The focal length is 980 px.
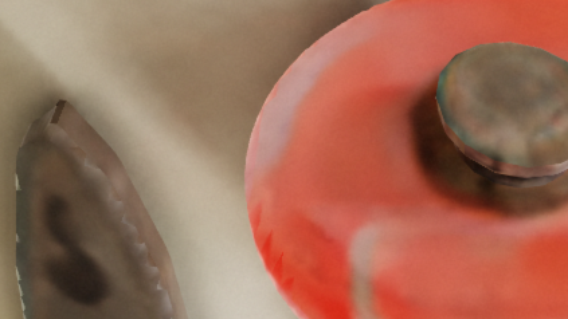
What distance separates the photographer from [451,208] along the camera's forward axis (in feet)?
0.432

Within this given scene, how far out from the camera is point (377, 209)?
13.2 cm

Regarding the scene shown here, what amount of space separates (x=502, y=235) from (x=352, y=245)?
0.067 feet

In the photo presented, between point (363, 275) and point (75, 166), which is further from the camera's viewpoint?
point (75, 166)

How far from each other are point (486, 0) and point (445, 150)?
0.116 feet

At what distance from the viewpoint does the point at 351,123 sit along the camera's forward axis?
0.143 meters

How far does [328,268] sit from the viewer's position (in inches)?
4.99

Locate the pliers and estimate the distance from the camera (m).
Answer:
(106, 248), 0.193 m

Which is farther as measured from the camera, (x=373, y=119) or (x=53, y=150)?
(x=53, y=150)

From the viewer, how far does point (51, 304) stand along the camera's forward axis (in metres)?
0.205

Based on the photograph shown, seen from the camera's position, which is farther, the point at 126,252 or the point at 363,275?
the point at 126,252

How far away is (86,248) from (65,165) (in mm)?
20

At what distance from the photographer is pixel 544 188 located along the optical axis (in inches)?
5.20

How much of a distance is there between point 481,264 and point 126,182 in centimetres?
8.7

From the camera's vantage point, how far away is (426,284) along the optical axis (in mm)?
126

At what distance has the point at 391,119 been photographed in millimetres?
143

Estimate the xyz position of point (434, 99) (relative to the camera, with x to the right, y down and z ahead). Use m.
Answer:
(0.022, -0.009, 0.145)

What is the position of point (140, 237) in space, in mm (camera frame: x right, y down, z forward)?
(-28, 15, 193)
